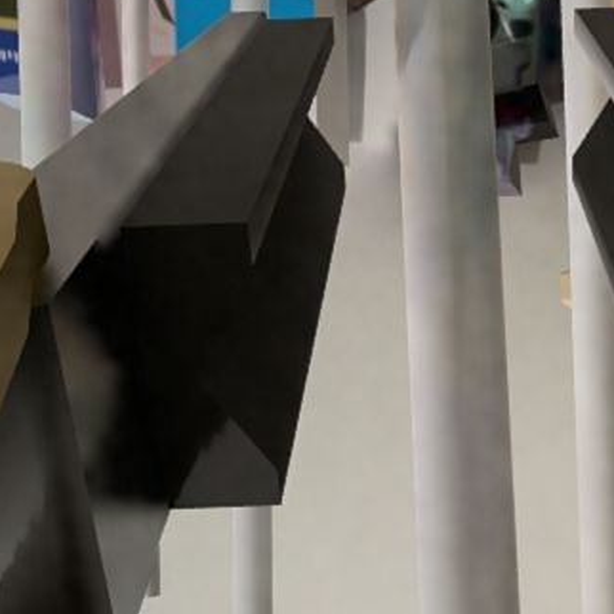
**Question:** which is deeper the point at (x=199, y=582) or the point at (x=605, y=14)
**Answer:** the point at (x=199, y=582)

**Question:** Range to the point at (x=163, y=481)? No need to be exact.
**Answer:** 8 cm

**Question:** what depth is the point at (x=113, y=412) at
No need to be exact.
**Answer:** 7 cm

